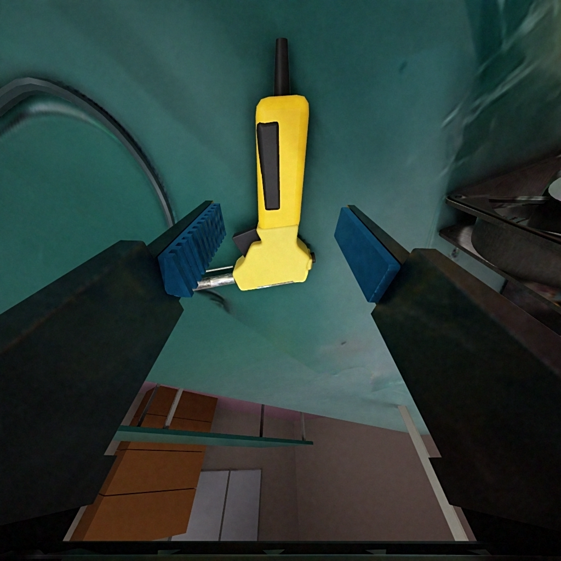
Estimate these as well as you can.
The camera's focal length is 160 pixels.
Do I correct left or right to get aligned with the black cord @ (20, 92)? Reply in plain English.
=> Pretty sure it's left.
Operator check: the spot at (241, 38) left or right of TCP? Reply in plain English.
=> The spot at (241, 38)? left.
What lateral offset separates the spot at (108, 200) from the gripper's fingertips? Reply in plain English.
=> 161 millimeters to the left, more or less.
State the distance between the gripper fingertips and the spot at (382, 221). Reply in plain English.
=> Around 135 millimeters, I'd say.
How far forward along the gripper's pointing direction does the black cord @ (20, 92) sit relative to the gripper's fingertips? Reply in plain English.
=> Still 72 millimeters.
